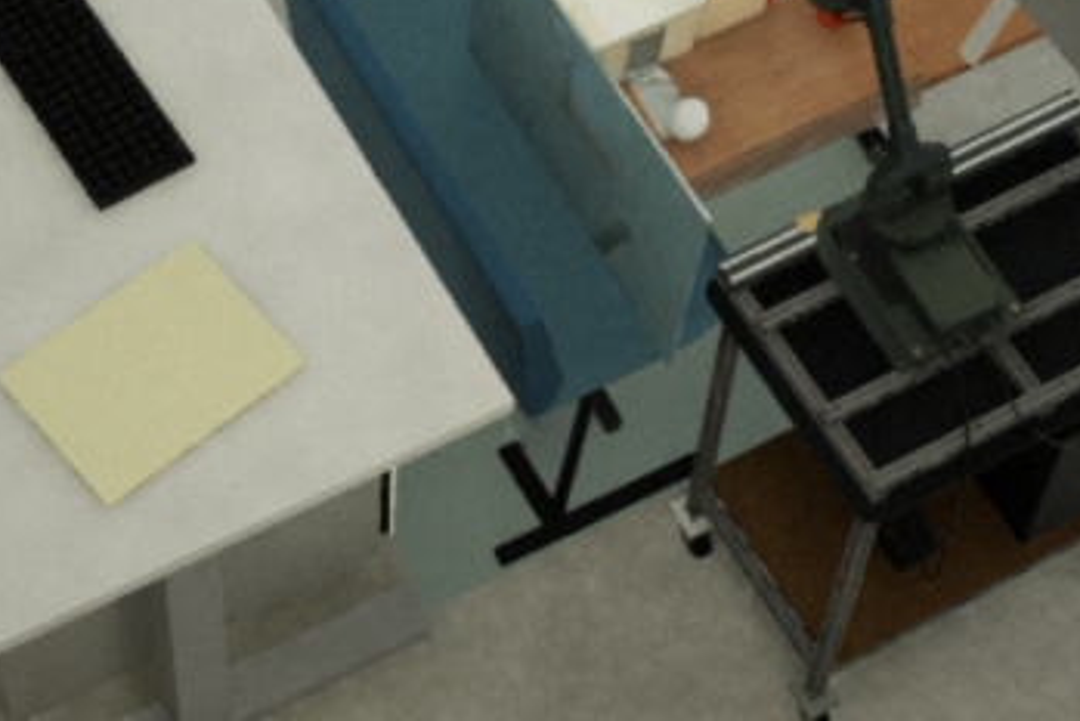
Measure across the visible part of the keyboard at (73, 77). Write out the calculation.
True size ~ 13.4 cm
Edges: (28, 108), (119, 46)
Size in the image = sqrt((119 - 28)**2 + (108 - 46)**2) = 110 px
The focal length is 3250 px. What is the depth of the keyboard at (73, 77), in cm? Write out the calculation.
Depth = focal length * true size / size in the image = 3250 * 13.4 / 110 = 395.9 cm
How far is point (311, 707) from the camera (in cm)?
419.3
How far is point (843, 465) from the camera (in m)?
3.675
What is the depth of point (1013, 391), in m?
3.729
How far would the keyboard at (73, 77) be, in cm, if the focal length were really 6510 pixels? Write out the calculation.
Depth = focal length * true size / size in the image = 6510 * 13.4 / 110 = 793.0 cm
